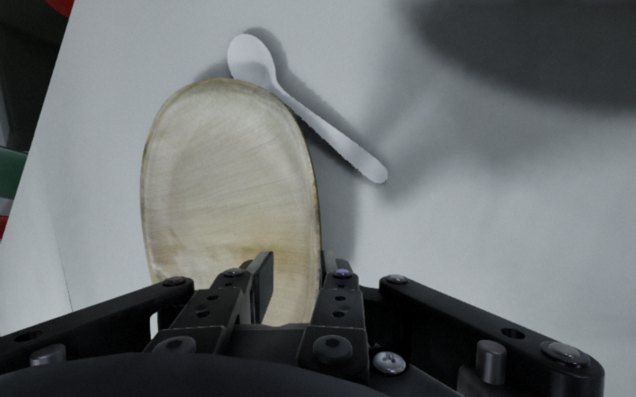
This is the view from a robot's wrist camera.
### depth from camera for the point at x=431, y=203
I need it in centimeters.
16.1 cm

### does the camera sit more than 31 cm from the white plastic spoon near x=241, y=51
No

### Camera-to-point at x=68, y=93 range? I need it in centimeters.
52.0 cm

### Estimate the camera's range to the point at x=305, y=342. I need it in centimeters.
5.2 cm

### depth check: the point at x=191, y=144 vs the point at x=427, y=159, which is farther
The point at x=191, y=144

